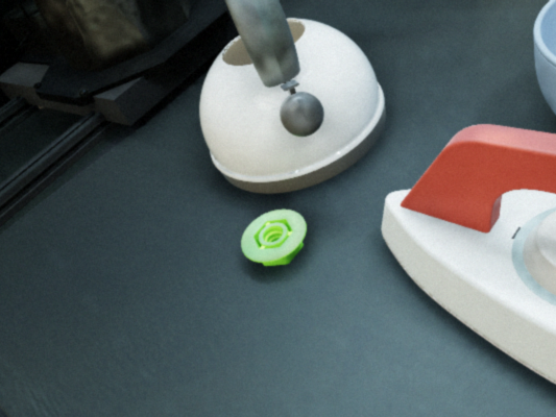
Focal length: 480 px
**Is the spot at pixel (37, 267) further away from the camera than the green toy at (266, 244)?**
Yes

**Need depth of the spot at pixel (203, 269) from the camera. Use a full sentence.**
In camera coordinates, the spot at pixel (203, 269) has a depth of 11in.

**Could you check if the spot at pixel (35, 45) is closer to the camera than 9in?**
No

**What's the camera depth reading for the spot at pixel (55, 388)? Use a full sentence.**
The spot at pixel (55, 388) lies at roughly 10in from the camera.

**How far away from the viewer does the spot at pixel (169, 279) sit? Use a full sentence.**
Relative to the camera, the spot at pixel (169, 279) sits at a depth of 11in.

